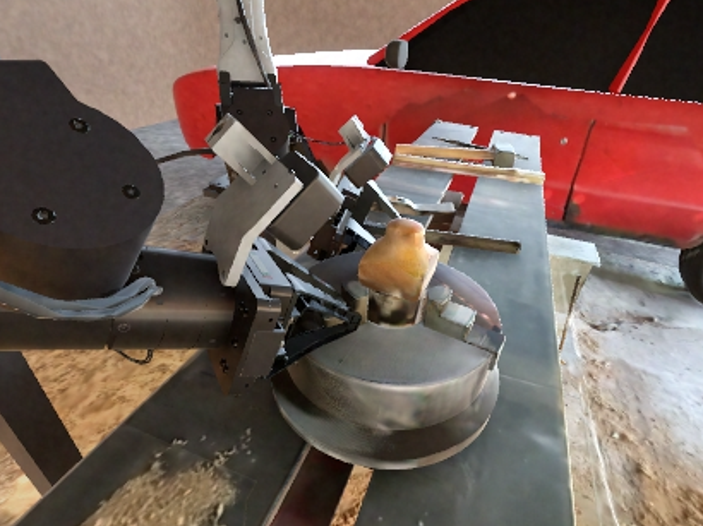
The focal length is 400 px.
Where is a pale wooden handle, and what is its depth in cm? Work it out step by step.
Position in the image: (530, 179)
Edge pixels: (392, 159), (544, 178)
Apparent size = sqrt((544 - 392)^2 + (178 - 159)^2) = 153 px
True size ≈ 33.4 cm
Depth = focal length * true size / apparent size = 400 * 33.4 / 153 = 87.3 cm
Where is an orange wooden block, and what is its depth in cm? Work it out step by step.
Position in the image: (400, 268)
Edge pixels: (384, 292), (419, 222)
Apparent size = sqrt((419 - 384)^2 + (292 - 222)^2) = 78 px
True size ≈ 5.7 cm
Depth = focal length * true size / apparent size = 400 * 5.7 / 78 = 29.2 cm
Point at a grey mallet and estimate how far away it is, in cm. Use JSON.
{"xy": [504, 151], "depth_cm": 92.2}
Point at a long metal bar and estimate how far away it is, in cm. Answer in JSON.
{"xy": [513, 247], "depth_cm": 58.7}
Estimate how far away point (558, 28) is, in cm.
170.2
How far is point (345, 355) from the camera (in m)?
0.279
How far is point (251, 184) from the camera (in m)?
0.215
